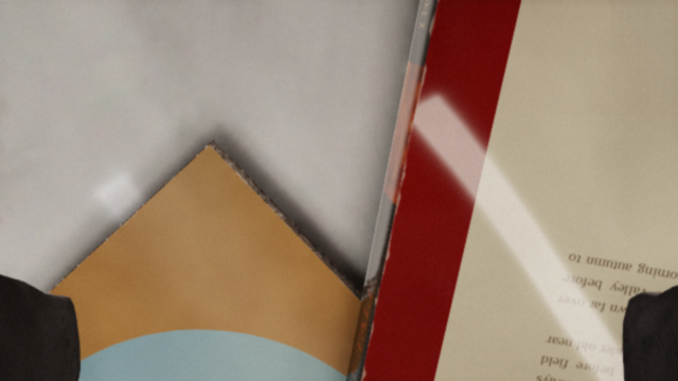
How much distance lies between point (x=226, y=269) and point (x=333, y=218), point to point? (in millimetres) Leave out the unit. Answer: 23
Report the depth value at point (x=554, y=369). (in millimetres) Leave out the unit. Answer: 126
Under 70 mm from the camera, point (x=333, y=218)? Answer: no
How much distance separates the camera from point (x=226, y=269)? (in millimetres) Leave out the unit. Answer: 132
